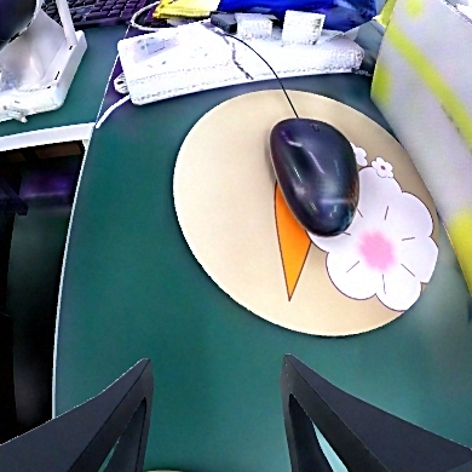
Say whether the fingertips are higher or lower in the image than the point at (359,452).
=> Higher.
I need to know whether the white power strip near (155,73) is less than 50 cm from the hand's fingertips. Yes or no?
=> Yes.
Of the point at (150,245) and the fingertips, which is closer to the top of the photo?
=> The point at (150,245).
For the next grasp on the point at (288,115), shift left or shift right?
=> Right.
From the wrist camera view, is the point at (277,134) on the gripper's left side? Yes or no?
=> No.
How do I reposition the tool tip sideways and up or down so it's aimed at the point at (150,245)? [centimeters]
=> Left: 4.3 cm, up: 1.0 cm.
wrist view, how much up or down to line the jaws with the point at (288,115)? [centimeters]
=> Up: 10.3 cm.
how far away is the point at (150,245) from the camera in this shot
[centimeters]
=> 20.7 cm.
